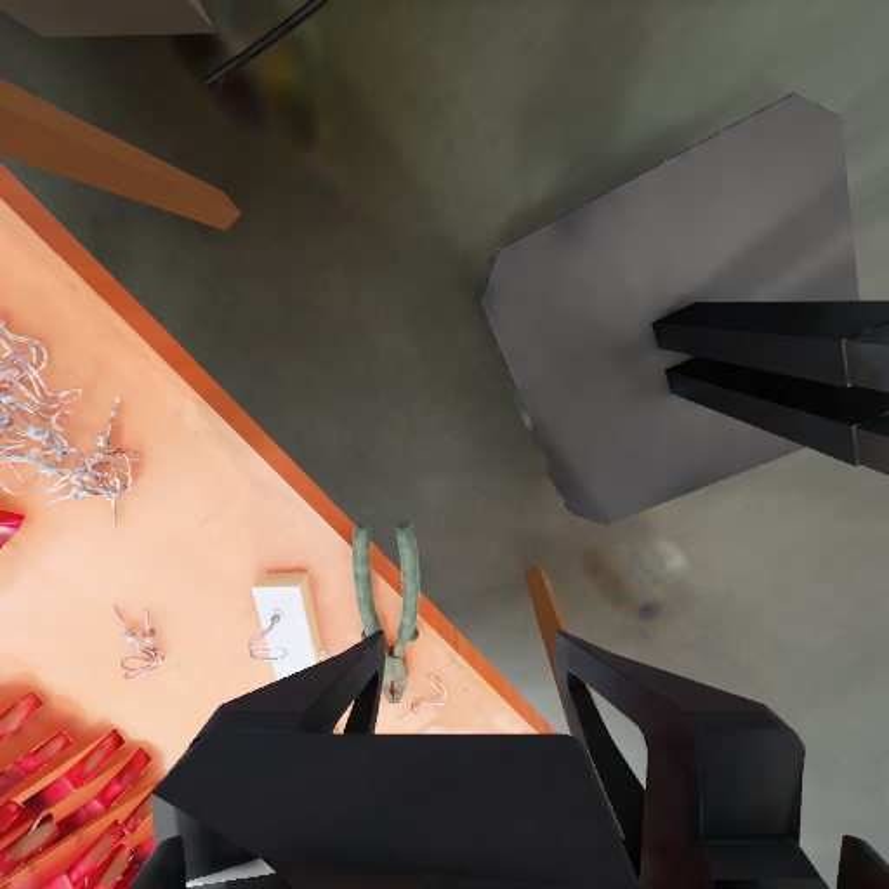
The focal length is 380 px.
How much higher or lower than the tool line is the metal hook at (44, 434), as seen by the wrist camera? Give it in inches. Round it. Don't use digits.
three inches up
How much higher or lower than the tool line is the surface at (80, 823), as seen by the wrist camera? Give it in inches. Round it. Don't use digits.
ten inches down
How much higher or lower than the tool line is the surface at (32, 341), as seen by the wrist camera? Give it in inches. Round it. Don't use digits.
five inches up
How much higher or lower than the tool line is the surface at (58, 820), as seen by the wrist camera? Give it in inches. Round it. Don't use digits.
ten inches down
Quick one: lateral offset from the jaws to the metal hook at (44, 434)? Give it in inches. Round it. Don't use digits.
ten inches to the left
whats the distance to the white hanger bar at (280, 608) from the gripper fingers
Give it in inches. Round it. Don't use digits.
seven inches
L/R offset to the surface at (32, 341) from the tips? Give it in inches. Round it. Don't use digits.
ten inches to the left
